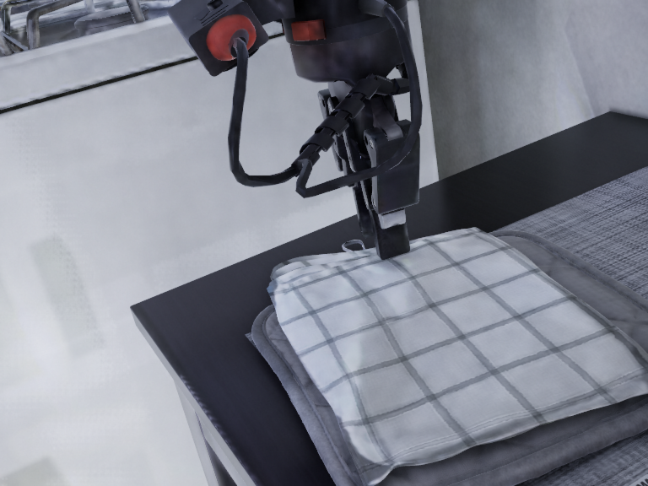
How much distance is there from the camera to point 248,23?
364mm

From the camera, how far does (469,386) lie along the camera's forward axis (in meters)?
0.378

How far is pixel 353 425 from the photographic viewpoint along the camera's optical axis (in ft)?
1.204

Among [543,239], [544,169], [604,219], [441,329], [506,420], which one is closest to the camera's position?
[506,420]

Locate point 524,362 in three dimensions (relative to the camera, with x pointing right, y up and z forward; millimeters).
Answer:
(104, -62, 387)

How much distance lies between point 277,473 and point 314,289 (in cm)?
15.2

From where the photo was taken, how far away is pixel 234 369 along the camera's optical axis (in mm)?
459

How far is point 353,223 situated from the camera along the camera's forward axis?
61.9 cm

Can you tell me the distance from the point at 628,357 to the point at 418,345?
109 mm

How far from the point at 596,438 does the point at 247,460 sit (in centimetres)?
17.1

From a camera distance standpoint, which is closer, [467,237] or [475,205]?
[467,237]

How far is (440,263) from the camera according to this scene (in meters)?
0.498

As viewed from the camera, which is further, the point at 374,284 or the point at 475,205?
the point at 475,205

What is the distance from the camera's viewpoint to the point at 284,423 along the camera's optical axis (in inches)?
15.96

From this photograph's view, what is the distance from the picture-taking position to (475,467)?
1.107 ft

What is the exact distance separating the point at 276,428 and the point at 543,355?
0.481ft

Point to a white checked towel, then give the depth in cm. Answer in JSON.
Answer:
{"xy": [397, 380], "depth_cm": 39.4}

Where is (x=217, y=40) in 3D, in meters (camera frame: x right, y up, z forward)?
(-0.052, 0.098, 0.361)
